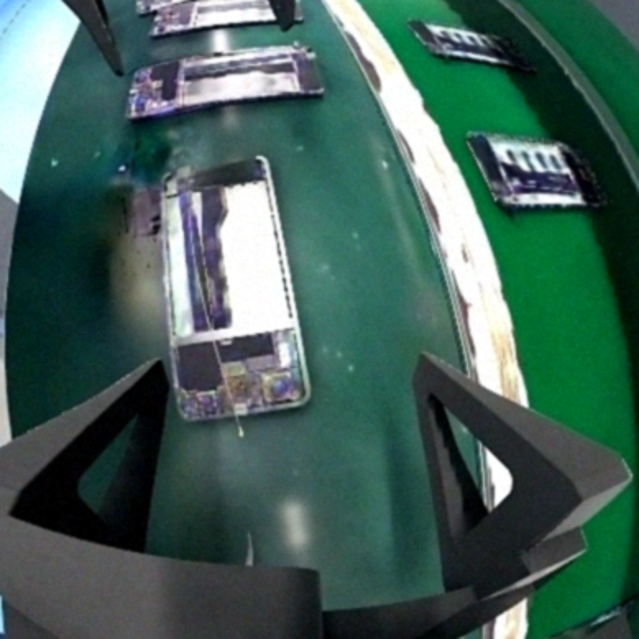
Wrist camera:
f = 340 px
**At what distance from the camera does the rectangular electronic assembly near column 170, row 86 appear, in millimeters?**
Roughly 221 mm from the viewpoint.

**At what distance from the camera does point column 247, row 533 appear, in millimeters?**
Roughly 170 mm from the viewpoint.

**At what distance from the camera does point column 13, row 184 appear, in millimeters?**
Roughly 936 mm from the viewpoint.

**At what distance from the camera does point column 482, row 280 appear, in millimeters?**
Roughly 215 mm from the viewpoint.

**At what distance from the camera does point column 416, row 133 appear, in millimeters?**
Roughly 237 mm from the viewpoint.

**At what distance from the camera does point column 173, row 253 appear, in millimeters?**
Roughly 194 mm from the viewpoint.

